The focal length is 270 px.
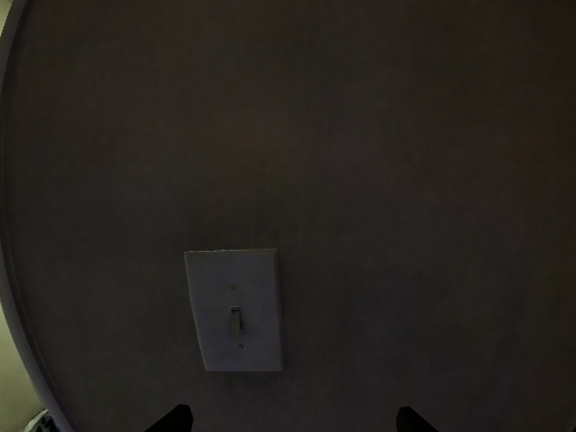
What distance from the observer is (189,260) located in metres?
0.220

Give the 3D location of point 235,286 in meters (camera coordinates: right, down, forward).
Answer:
(-0.045, 0.059, 0.226)

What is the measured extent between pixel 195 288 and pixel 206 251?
3.5 cm

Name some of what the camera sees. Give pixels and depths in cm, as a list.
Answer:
- light switch (258, 272): 22.3 cm

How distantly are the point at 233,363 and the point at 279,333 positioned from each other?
0.191ft

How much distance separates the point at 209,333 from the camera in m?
0.230

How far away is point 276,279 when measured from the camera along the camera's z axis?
225 millimetres

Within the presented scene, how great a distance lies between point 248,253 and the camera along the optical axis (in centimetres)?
22.1

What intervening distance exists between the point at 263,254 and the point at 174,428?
156 mm

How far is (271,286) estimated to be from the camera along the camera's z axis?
22.5 cm

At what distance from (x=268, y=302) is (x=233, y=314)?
0.034 m

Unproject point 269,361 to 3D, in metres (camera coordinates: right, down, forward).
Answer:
(-0.019, 0.137, 0.234)

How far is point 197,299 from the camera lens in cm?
22.5

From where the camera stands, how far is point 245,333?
9.13 inches

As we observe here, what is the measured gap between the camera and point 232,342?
23.3cm
